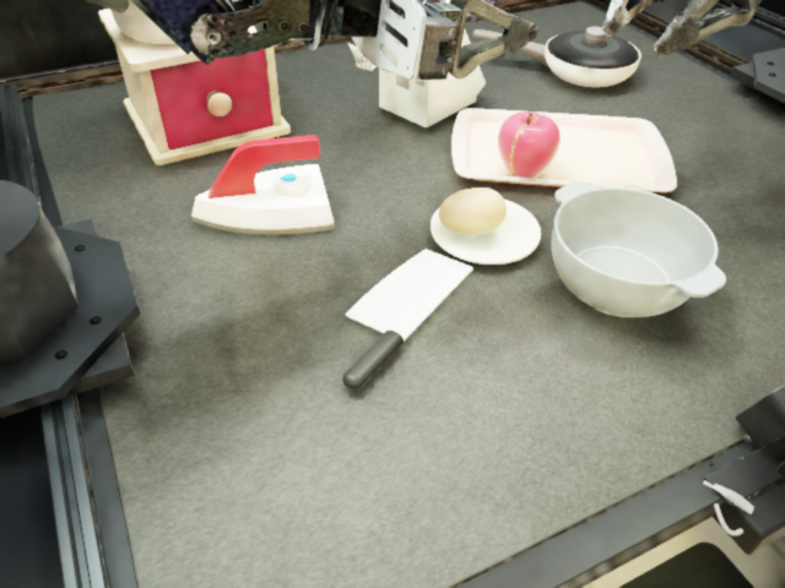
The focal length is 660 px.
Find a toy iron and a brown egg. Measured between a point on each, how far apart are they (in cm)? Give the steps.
Toy iron: at (285, 199), depth ≈ 59.8 cm
Brown egg: at (463, 205), depth ≈ 57.3 cm
Difference across the image ≈ 15.9 cm
Depth difference = 59.8 − 57.3 = 2.5 cm
Straight-line distance = √(difference across the image² + depth difference²) = √(15.9² + 2.5²) = 16.1 cm
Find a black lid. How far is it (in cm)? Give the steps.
Position in the image: (572, 52)
Edge pixels: (548, 48), (635, 48)
Apparent span = 635 − 548 = 87 px
True span ≈ 10.8 cm
Distance = focal length × true span / apparent span = 660 × 10.8 / 87 = 81.9 cm
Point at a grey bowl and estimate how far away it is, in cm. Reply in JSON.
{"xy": [635, 249], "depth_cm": 58.1}
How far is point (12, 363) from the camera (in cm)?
44.0
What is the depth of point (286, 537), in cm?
39.0
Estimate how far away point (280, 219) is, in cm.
59.2
